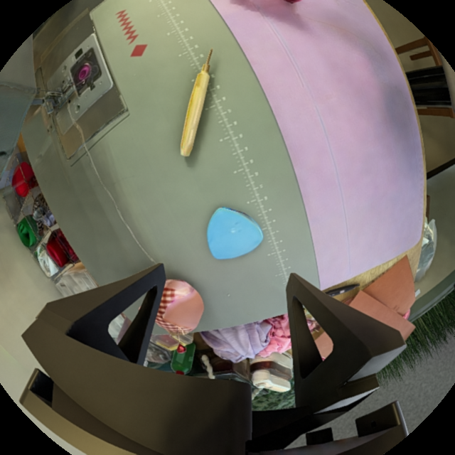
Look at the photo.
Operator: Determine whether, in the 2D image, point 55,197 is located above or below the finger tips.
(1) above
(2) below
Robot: 1
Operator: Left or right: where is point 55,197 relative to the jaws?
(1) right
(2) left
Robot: 2
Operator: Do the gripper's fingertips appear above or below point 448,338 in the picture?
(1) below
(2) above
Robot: 2
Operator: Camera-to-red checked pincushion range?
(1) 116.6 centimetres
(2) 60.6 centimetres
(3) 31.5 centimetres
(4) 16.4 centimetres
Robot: 4
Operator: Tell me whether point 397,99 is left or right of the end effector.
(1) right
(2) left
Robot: 1
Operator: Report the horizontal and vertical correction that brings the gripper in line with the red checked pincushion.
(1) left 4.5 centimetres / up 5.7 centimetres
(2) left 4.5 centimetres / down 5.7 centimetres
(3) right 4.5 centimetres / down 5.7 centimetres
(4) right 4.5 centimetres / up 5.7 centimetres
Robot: 2
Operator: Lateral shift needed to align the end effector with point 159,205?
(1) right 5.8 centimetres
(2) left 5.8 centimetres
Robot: 2
